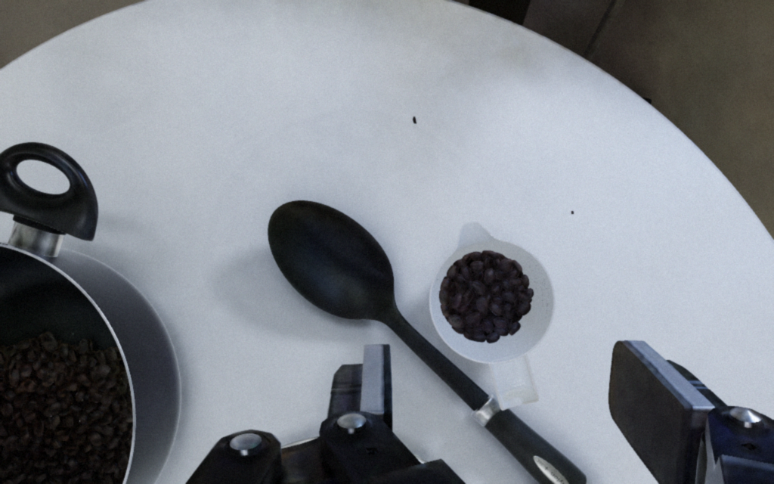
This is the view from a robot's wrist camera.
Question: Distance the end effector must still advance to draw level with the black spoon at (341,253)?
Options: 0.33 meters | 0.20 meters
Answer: 0.33 meters

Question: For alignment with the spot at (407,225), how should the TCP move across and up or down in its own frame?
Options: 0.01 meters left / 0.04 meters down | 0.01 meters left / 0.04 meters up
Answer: 0.01 meters left / 0.04 meters down

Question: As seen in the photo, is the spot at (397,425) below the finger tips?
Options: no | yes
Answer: yes

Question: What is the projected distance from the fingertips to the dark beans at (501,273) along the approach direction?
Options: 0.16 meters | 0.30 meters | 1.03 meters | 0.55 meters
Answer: 0.30 meters

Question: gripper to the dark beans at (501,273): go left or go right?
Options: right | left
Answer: right

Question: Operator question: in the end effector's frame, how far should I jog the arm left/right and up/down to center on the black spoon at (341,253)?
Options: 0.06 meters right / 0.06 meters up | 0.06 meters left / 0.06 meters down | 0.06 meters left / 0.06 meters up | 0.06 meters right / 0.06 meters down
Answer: 0.06 meters left / 0.06 meters down

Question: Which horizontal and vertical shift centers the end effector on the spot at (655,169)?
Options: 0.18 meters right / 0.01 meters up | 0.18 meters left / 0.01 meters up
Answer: 0.18 meters right / 0.01 meters up

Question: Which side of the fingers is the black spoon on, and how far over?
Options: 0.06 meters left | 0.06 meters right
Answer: 0.06 meters left

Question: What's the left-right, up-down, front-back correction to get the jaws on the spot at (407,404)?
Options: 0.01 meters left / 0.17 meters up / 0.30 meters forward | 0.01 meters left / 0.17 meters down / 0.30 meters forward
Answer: 0.01 meters left / 0.17 meters down / 0.30 meters forward

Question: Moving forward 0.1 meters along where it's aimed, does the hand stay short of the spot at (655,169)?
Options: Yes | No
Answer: Yes

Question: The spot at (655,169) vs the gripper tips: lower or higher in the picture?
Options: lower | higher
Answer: higher

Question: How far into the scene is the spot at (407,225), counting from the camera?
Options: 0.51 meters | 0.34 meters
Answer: 0.51 meters

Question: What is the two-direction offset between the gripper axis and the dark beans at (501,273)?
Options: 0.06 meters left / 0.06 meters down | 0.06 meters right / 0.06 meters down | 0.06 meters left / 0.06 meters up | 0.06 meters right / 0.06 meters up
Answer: 0.06 meters right / 0.06 meters down

